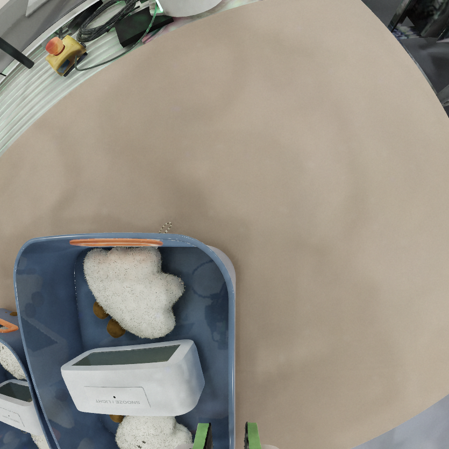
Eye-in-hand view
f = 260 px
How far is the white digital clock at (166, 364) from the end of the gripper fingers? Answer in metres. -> 0.071 m
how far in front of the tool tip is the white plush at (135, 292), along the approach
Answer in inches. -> 1.6 in
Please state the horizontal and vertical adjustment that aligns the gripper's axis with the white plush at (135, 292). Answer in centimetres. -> left 7.8 cm, up 9.9 cm
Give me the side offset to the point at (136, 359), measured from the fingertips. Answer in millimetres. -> left 83 mm
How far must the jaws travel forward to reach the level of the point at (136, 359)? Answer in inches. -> 2.0 in
